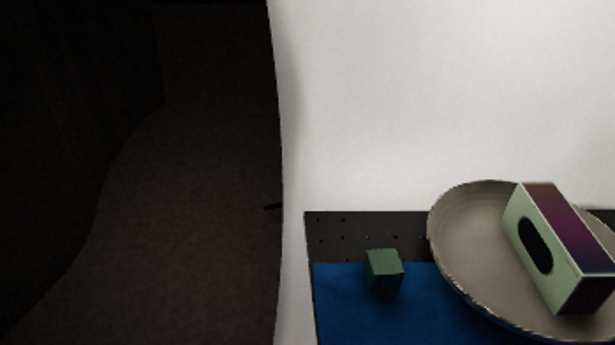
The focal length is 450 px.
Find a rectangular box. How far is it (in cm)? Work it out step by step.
Position in the image: (540, 240)
Endpoints: (527, 270), (586, 225)
Size in the image = √((586 − 527)² + (270 − 225)²) = 74 px
Physical size ≈ 7.2 cm
Distance from the camera = focal length × physical size ÷ size in the image = 450 × 7.2 ÷ 74 = 43.8 cm
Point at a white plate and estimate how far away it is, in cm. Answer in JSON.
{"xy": [464, 261], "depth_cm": 47.0}
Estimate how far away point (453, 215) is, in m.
0.518
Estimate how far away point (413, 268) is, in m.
0.468
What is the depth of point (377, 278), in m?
0.431
